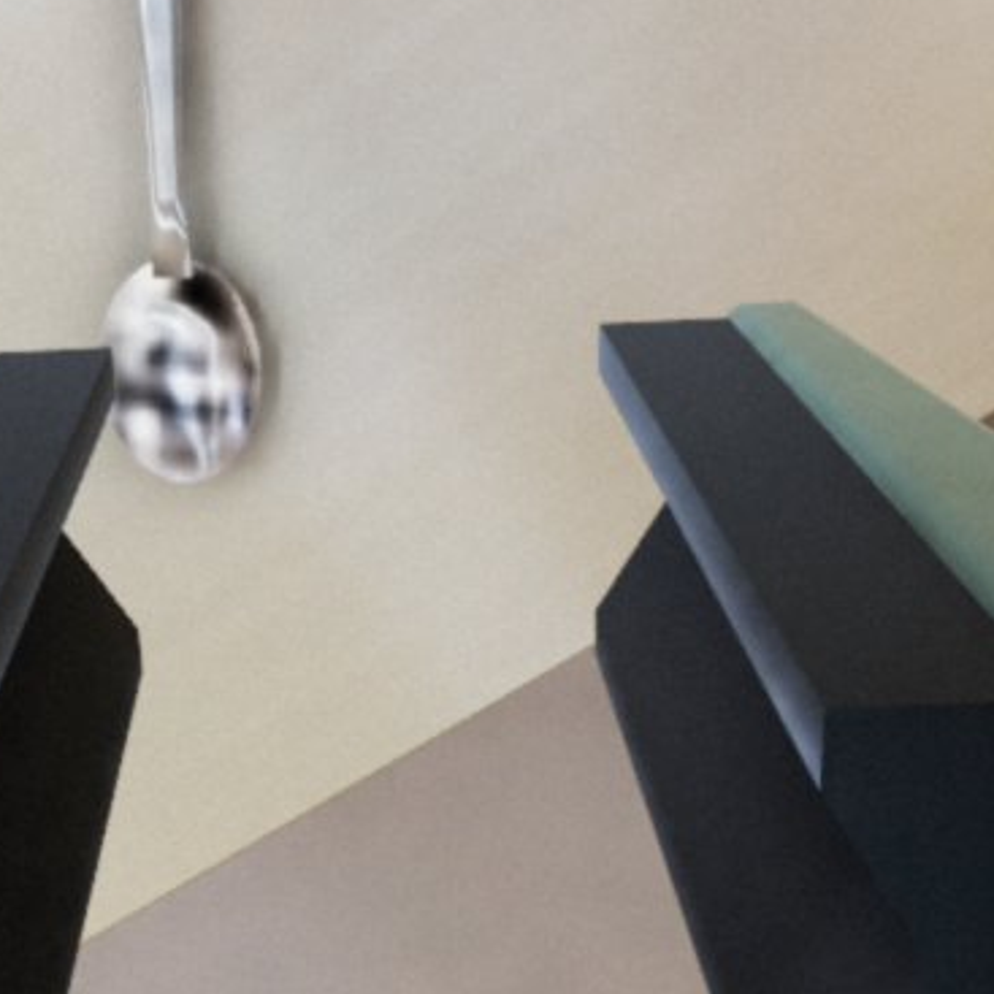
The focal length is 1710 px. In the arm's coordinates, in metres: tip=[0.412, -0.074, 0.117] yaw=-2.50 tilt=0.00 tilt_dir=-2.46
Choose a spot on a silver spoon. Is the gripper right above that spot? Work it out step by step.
Silver spoon: at (174, 342)
Where the gripper would land: (338, 107)
Gap right in the image ≈ -0.030 m
Gap up in the image ≈ -0.036 m
Image right, in the arm's axes = (cos(yaw), sin(yaw)) = (cos(-2.50), sin(-2.50)) = (-0.801, -0.598)
Image up, in the arm's axes = (-sin(yaw), cos(yaw)) = (0.598, -0.801)
Move = gap right × image right + gap up × image up = -0.030 × (-0.801, -0.598) + (-0.036) × (0.598, -0.801) = (0.003, 0.047) m
New position = tip + move = (0.412, -0.074) + (0.003, 0.047) = (0.415, -0.027) m
Length of the move = √(0.003² + 0.047²) = 0.047 m
Lined up (within 0.02 m)? 0.047 ≥ 0.02, so no
